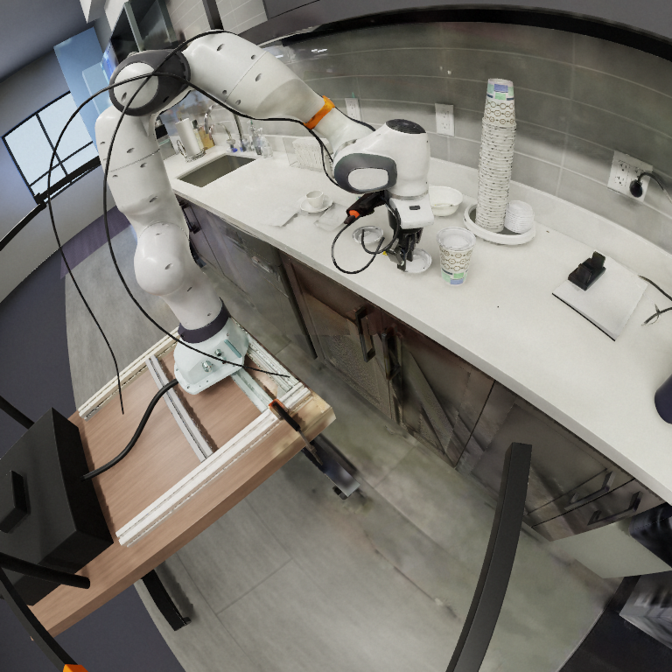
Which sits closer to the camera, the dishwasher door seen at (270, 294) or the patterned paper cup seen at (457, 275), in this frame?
The closer one is the patterned paper cup.
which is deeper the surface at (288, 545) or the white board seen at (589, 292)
The surface at (288, 545), I'd say.
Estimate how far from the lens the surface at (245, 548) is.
It's roughly 1169 mm from the lens.
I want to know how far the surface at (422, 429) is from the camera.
Estimated at 1175 mm.
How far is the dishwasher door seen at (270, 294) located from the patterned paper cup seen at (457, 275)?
About 960 mm.
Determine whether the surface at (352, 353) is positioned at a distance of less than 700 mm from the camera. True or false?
false
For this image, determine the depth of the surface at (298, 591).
The surface at (298, 591) sits about 1025 mm away.
